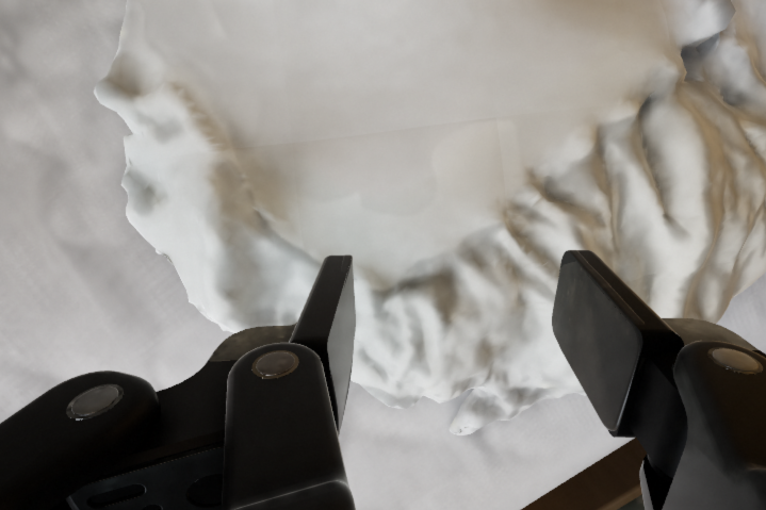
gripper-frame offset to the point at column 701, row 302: right: 20 cm; down: 10 cm; forward: 16 cm
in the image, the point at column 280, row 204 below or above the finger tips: above
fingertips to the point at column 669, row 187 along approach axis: 16 cm
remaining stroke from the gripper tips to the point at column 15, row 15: 22 cm
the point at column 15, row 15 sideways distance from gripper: left: 27 cm
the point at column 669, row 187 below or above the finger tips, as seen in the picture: above
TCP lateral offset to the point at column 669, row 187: right: 15 cm
